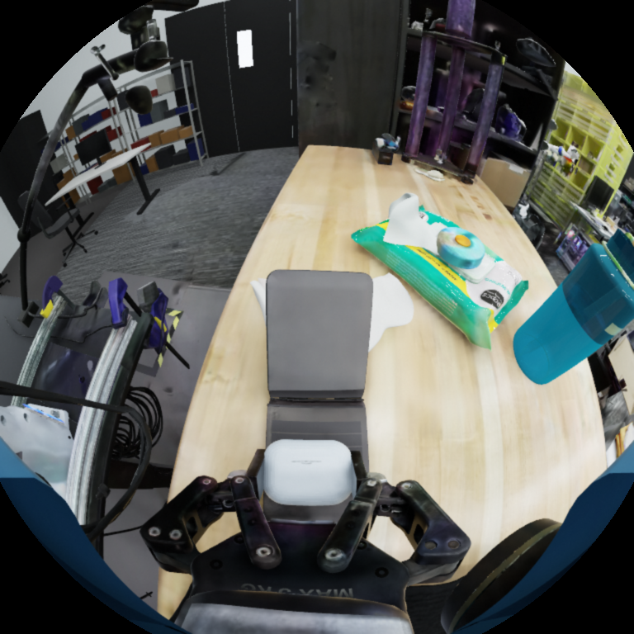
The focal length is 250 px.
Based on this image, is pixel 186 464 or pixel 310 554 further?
pixel 186 464

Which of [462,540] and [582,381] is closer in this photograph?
[462,540]

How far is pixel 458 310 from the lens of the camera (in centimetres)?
25.0

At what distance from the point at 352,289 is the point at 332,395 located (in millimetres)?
101

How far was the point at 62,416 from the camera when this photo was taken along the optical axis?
209 millimetres

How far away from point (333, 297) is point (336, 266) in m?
0.137

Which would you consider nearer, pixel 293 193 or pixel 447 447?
pixel 447 447

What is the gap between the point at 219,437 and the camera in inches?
7.99

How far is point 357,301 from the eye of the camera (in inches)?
8.25

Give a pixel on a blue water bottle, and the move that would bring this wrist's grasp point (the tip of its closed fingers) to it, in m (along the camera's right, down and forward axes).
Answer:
(551, 348), offset (0.269, -0.070, 0.025)

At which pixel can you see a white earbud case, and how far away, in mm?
(298,481), 132 mm

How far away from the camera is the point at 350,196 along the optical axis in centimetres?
45.3

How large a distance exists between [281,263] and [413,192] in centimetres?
37.4

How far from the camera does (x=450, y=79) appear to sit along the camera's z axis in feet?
1.291

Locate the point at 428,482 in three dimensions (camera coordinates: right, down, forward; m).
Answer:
(0.104, 0.155, 0.178)

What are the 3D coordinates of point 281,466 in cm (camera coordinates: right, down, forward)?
(-2.3, 9.7, 13.8)

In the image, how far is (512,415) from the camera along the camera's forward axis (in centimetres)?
20.7

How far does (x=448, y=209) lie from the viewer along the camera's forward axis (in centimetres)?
45.2

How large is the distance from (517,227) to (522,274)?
213mm

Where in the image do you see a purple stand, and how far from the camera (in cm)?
(489,106), 35.4 cm

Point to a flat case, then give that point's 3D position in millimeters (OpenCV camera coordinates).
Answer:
(305,366), at (-11, 44, 219)
